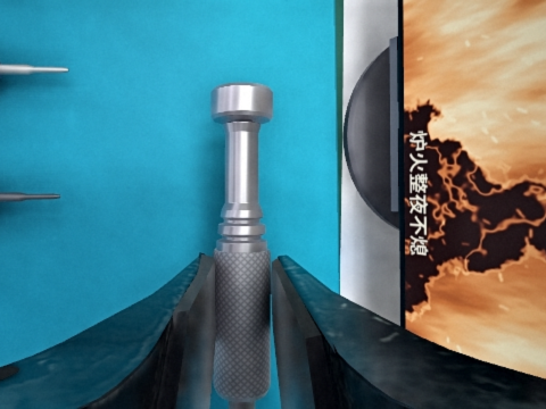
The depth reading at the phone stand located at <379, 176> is 14.2cm.
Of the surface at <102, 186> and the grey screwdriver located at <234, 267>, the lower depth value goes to the grey screwdriver located at <234, 267>.
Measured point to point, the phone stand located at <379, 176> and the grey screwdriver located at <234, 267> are 6.7cm apart.
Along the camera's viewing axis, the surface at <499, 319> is 9.8cm out.
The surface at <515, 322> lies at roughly 9.5cm from the camera.
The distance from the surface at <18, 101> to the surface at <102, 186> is 3.9cm.
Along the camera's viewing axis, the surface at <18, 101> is 12.4cm out.
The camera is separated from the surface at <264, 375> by 10.6cm.
